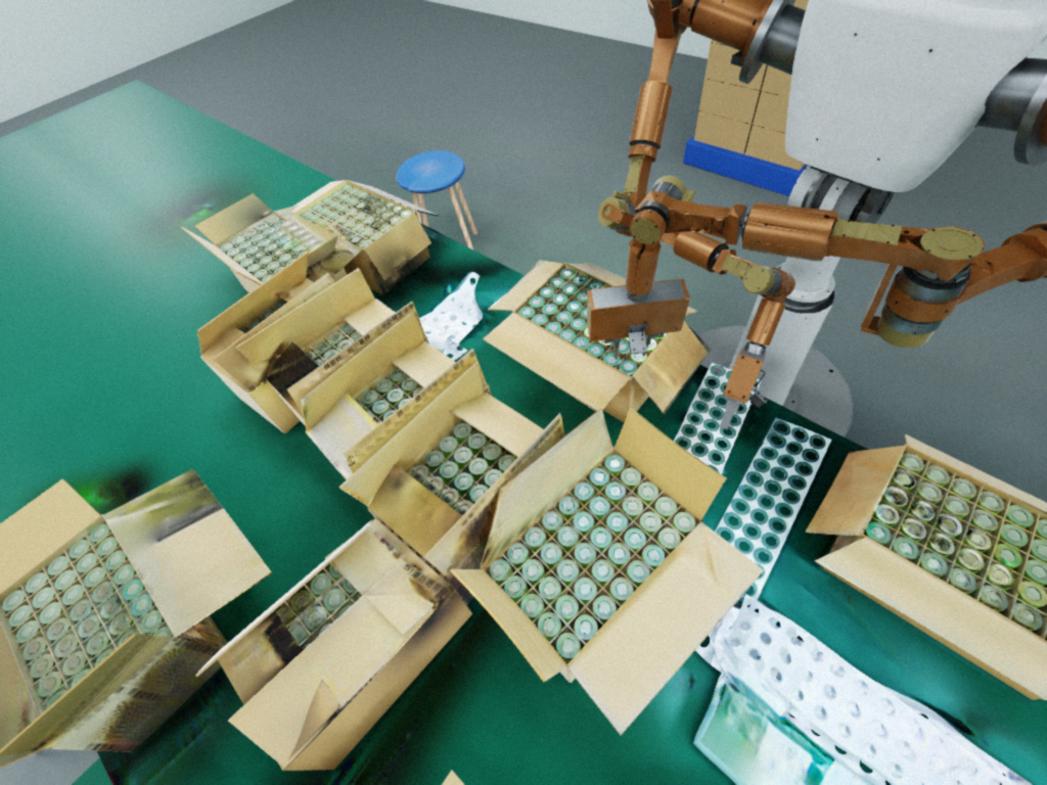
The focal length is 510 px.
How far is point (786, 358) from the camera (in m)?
1.299
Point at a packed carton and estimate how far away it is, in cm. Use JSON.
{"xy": [419, 606], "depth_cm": 73.6}
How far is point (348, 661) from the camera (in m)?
0.702
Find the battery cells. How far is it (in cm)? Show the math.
Location: (584, 494)
Edge pixels: (574, 545), (578, 484)
Span in pixels = √((578 - 574)² + (545 - 484)²) = 61 px
True span ≈ 10.0 cm
Depth = focal length · true span / span in pixels = 510 · 10.0 / 61 = 83.6 cm
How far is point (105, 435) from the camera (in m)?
1.194
